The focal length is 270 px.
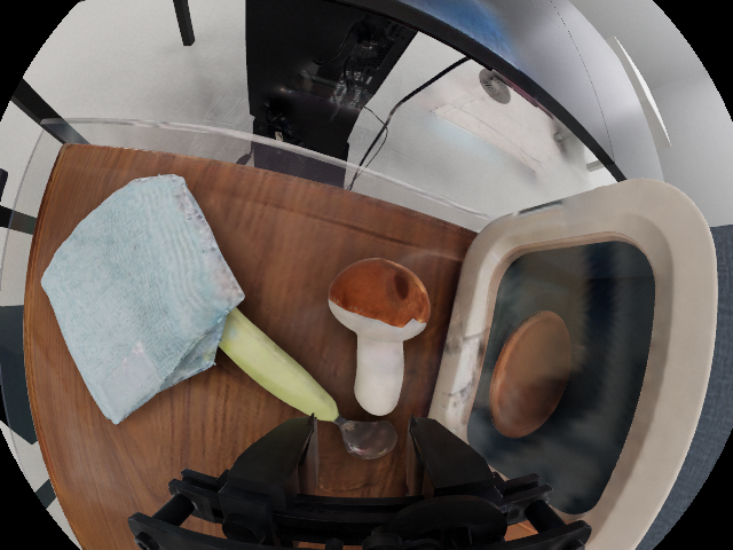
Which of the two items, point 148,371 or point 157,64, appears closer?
point 148,371

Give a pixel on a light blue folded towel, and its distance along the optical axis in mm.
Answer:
(140,313), 99 mm

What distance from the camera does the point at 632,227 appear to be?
0.222 feet

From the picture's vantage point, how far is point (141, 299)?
0.098 meters

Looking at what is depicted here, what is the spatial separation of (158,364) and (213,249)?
6.4 cm

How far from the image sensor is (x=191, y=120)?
700mm

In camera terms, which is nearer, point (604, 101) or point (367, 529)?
point (367, 529)

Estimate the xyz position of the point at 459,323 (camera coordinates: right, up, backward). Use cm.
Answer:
(5.7, -3.0, -15.8)

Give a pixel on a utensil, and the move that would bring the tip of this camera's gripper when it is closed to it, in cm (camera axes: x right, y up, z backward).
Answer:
[270, 358], offset (-4.4, 2.4, -3.4)

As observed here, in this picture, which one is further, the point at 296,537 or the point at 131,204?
the point at 131,204

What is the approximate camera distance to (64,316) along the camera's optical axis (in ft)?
0.284

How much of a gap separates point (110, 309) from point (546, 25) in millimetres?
530

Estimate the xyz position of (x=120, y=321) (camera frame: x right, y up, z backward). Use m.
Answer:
(-0.123, -0.023, -0.096)

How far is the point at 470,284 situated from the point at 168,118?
106.6cm

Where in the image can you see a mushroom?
[379, 303]

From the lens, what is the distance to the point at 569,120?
18.4cm

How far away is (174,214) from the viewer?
0.108m

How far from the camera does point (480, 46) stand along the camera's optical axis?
144mm

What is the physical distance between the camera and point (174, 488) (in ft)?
0.139

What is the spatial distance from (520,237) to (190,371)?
18.3 cm
